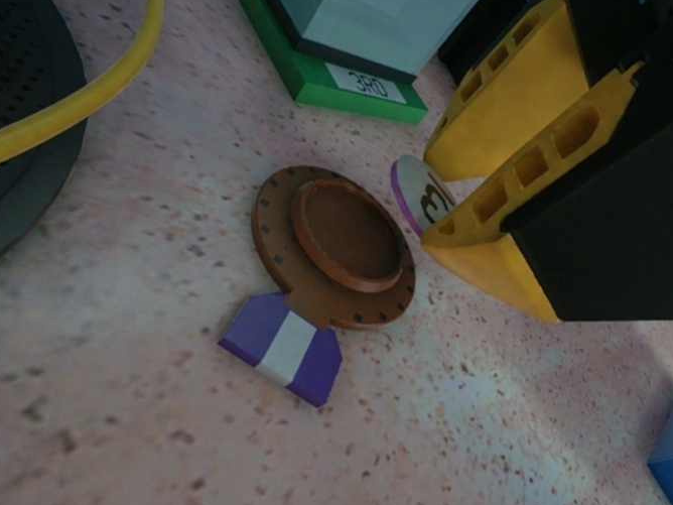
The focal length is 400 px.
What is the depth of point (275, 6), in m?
0.194
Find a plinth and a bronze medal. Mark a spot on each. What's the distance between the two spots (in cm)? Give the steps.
Plinth: at (317, 82), depth ≈ 18.9 cm
Bronze medal: at (325, 226), depth ≈ 14.5 cm
Offset across the image ≈ 7.2 cm
Depth offset = 18.9 − 14.5 = 4.4 cm
Straight-line distance = √(offset across the image² + depth offset²) = √(7.2² + 4.4²) = 8.4 cm
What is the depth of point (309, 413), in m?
0.115
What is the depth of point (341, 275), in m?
0.134
